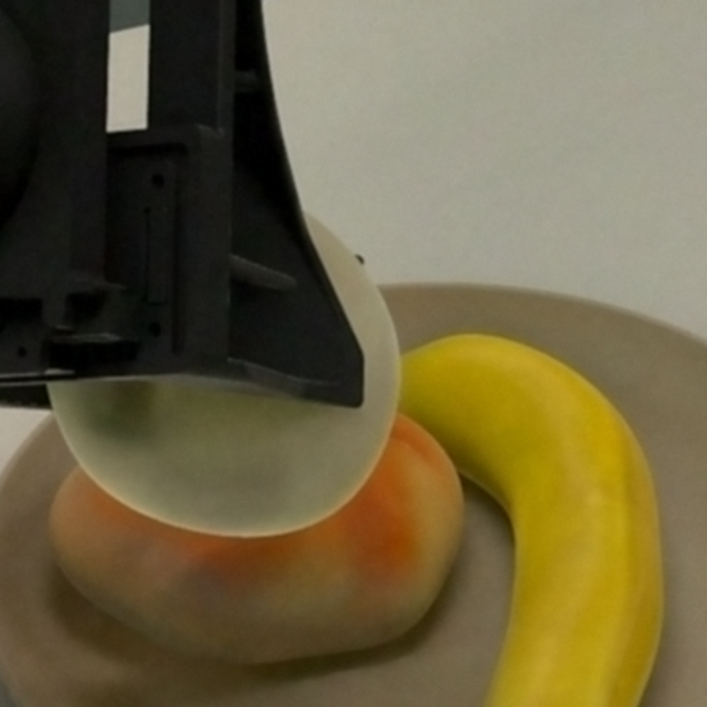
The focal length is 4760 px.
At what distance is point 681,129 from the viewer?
4.502ft

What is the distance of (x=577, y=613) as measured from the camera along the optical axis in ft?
3.705

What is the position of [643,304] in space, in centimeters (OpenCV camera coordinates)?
(8.0, -1.4, 130.3)

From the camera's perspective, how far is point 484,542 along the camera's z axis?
1.212 m

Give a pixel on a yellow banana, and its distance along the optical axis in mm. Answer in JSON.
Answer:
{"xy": [604, 646], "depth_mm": 1121}

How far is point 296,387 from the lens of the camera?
996 millimetres

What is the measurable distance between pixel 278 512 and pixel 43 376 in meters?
0.076

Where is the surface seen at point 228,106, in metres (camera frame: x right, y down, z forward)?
(-0.025, -0.050, 0.958)

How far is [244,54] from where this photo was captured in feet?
3.202

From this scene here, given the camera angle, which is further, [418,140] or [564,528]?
[418,140]

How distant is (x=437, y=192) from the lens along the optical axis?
134.9cm

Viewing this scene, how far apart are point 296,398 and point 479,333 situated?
0.262 metres

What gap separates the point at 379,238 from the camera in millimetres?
1332

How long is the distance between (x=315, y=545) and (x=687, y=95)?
283mm

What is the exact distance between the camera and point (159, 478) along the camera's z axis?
1013 millimetres

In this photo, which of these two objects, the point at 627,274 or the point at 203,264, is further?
the point at 627,274

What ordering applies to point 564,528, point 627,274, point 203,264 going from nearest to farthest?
1. point 203,264
2. point 564,528
3. point 627,274
